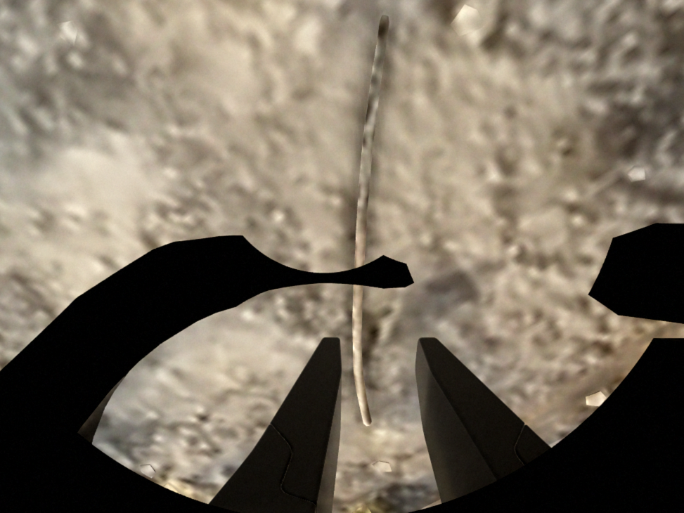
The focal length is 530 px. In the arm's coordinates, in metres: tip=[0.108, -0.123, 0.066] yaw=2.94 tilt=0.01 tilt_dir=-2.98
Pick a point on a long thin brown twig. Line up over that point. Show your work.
Long thin brown twig: at (358, 252)
Where the gripper would land: (363, 259)
Gap right in the picture ≈ -0.002 m
Gap up in the picture ≈ 0.003 m
Picture right, in the arm's axes = (cos(yaw), sin(yaw)) = (cos(2.94), sin(2.94)) = (-0.980, 0.200)
Picture up, in the arm's axes = (-sin(yaw), cos(yaw)) = (-0.200, -0.980)
Move = gap right × picture right + gap up × picture up = -0.002 × (-0.980, 0.200) + 0.003 × (-0.200, -0.980) = (0.001, -0.003) m
New position = tip + move = (0.108, -0.123) + (0.001, -0.003) = (0.109, -0.126) m
Distance to move = √(0.001² + (-0.003)²) = 0.003 m
Lined up before the move (within 0.02 m)? 0.003 < 0.02, so yes
